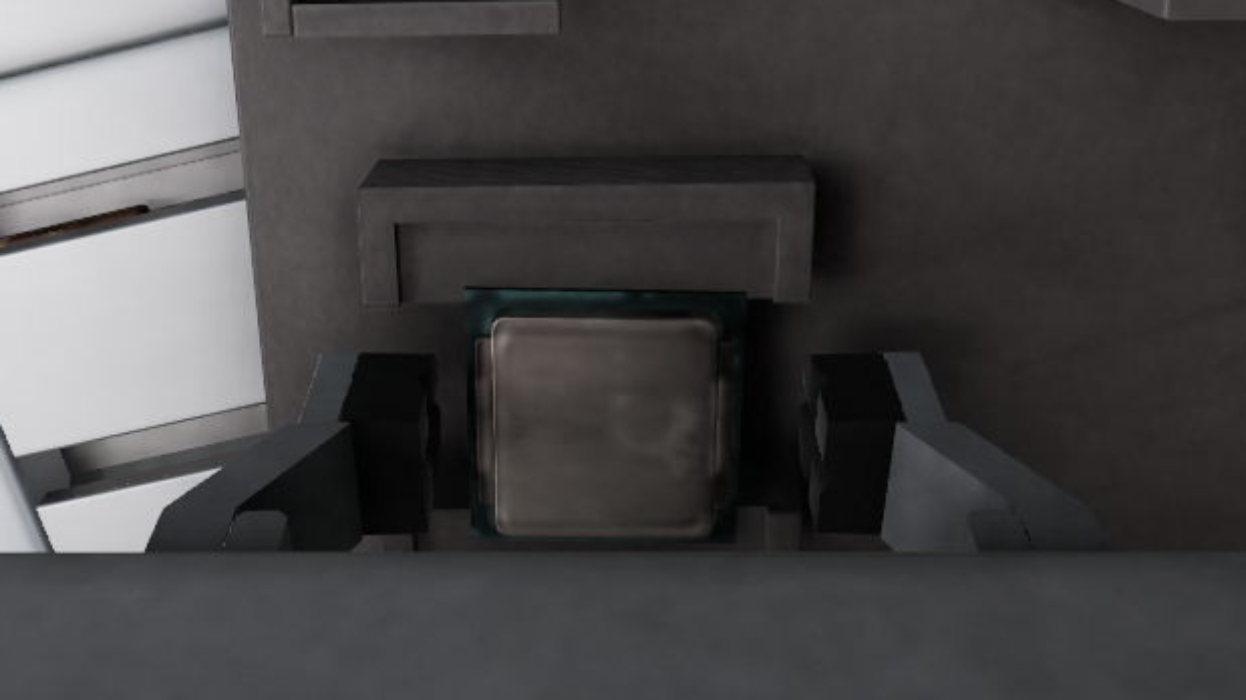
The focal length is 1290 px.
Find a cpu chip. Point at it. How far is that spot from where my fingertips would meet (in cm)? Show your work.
Where the fingertips would meet: pixel (620, 388), depth ≈ 17.4 cm
Cpu chip: pixel (578, 425), depth ≈ 17.0 cm
Ahead = object depth − fingertip depth = 17.0 − 17.4 = -0.4 cm
Right of the fingertips ≈ -0.6 cm
Down from the fingertips ≈ 0.4 cm
Straight-line distance = √(ahead² + right² + down²) = √((-0.4)² + (-0.6)² + 0.4²) = 0.8 cm
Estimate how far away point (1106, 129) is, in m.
0.17
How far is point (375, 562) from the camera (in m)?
0.12
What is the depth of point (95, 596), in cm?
11.5
